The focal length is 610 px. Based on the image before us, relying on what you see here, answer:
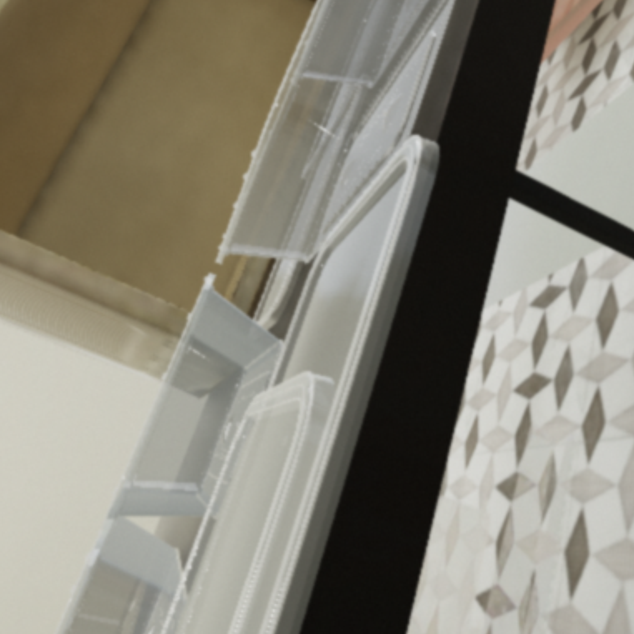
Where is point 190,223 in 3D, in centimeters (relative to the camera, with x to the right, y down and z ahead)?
(-14.8, -11.2, 74.3)

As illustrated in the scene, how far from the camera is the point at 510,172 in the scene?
6.54 inches

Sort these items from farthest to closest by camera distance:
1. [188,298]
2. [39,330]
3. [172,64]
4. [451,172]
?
[172,64] → [188,298] → [39,330] → [451,172]

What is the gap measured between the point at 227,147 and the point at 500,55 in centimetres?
63.4

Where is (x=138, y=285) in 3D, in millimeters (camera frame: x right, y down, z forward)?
(-198, -37, 715)

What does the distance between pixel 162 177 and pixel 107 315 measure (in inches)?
13.05

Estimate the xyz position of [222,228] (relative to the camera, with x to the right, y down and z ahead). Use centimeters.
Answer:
(-11.2, -10.8, 75.2)

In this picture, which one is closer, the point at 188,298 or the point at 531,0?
the point at 531,0

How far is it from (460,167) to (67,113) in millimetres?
623

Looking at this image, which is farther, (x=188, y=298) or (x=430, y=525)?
(x=188, y=298)

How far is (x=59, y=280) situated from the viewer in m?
0.424

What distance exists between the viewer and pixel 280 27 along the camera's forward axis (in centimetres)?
82.3

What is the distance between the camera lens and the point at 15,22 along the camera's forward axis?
0.478 meters

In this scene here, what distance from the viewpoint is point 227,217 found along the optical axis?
75.6 centimetres

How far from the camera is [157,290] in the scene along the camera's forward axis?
0.719 m

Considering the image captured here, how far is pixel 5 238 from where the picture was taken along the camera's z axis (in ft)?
1.375

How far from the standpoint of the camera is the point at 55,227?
0.703m

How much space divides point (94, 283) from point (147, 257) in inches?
11.85

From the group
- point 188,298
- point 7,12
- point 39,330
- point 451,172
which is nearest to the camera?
point 451,172

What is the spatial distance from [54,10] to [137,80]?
229mm

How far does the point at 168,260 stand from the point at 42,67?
23.8 centimetres

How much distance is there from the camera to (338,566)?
0.130 metres

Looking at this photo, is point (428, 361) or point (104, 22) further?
point (104, 22)
